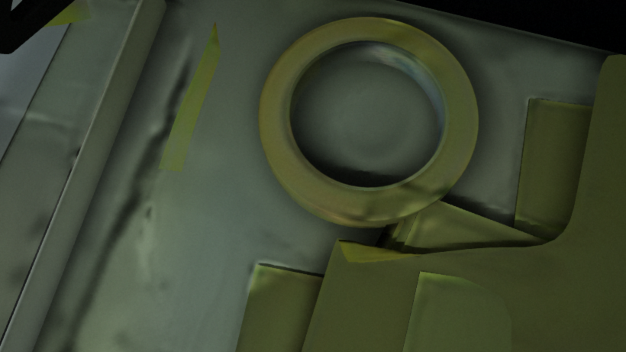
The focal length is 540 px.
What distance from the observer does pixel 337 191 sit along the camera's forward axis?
0.837 ft

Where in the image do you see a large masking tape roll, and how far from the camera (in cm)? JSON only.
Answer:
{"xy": [382, 33], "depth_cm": 27.8}

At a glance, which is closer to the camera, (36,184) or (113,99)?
(36,184)

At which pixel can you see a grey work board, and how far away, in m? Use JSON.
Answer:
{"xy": [20, 287], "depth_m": 0.234}

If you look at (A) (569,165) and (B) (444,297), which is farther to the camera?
(A) (569,165)

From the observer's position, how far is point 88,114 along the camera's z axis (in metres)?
0.256

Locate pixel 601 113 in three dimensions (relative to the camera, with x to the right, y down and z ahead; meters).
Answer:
(0.136, -0.030, 0.262)

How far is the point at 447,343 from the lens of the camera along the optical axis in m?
0.236

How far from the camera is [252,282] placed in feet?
0.850

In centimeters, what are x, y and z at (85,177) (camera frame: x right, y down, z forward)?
(-11.1, 0.1, 26.2)

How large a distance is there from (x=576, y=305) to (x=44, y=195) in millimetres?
240

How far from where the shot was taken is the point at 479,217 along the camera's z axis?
25.6 centimetres

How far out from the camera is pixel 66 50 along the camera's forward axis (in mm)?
266

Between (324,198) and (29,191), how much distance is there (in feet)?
0.446

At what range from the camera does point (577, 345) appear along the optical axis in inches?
9.15

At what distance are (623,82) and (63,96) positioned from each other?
0.269m

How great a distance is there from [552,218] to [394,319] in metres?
0.094

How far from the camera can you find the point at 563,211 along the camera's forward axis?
0.879 feet
